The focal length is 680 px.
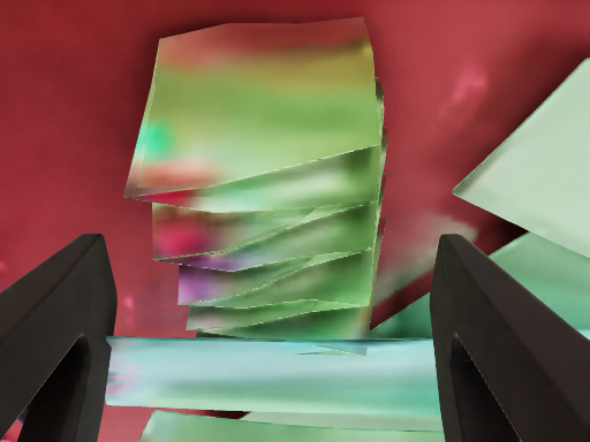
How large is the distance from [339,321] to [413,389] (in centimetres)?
3.5

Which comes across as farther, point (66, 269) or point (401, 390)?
point (401, 390)

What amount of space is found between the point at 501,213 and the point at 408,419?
7.2 centimetres

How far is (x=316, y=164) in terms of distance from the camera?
94 millimetres

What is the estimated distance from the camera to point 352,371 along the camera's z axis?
12.7cm

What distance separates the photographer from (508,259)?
13.0cm

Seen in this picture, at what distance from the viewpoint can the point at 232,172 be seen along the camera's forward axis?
8.5 cm

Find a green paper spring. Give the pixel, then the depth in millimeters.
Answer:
[256, 202], 88 millimeters

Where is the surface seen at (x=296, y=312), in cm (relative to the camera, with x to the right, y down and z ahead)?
(0.0, 1.4, 10.7)

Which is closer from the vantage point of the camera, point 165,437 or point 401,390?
point 165,437

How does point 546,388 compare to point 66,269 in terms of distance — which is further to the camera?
point 66,269

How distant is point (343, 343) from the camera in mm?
114

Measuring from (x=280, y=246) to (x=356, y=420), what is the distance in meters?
0.088

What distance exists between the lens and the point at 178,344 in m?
0.105

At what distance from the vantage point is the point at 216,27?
103 millimetres

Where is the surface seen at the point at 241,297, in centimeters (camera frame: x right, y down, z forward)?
(-0.8, 1.2, 10.3)

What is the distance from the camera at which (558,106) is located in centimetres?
10.3

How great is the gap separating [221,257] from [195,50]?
31 millimetres
